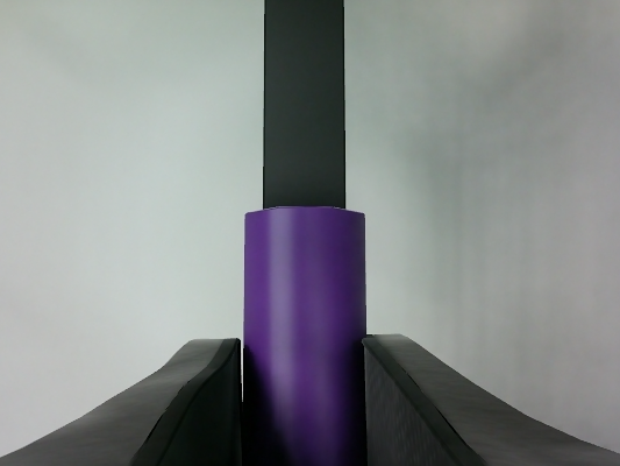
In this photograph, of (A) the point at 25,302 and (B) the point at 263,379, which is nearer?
(B) the point at 263,379

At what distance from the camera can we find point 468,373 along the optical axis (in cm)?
19.2

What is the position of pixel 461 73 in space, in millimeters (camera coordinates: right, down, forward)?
(44, -46, 208)

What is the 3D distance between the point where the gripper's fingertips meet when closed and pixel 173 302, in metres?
0.105

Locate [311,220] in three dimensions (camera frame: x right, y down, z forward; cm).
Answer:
(0.0, -0.2, 9.0)

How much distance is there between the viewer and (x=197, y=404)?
0.070 m

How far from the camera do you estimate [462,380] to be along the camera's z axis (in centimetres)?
7.3

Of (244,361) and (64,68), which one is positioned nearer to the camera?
(244,361)

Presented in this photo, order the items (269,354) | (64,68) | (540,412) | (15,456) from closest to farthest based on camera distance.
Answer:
(15,456), (269,354), (540,412), (64,68)

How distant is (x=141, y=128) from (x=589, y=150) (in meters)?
0.128

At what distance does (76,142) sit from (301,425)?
0.145 m

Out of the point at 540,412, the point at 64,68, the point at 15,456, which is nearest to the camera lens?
the point at 15,456

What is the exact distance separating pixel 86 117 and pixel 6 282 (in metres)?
0.052

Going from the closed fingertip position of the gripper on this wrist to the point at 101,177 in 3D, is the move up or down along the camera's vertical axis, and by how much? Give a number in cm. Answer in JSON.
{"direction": "up", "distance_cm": 3.6}

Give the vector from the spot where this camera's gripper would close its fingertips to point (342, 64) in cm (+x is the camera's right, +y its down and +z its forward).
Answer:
(0.6, -4.5, 0.8)

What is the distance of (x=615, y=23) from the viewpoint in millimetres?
211

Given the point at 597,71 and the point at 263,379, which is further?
the point at 597,71

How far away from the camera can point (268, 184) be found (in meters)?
0.103

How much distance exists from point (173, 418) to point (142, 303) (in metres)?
0.138

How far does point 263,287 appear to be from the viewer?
0.091 metres

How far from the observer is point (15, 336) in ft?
0.639

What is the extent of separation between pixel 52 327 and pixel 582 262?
14.6 cm

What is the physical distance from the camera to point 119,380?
0.631 feet

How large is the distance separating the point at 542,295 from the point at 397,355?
126 millimetres

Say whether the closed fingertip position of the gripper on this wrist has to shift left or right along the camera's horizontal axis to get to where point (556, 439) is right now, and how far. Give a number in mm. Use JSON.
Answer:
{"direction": "right", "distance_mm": 21}

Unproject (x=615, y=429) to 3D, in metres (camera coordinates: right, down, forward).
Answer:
(0.080, 0.051, 0.189)

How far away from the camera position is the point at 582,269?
19.7 cm
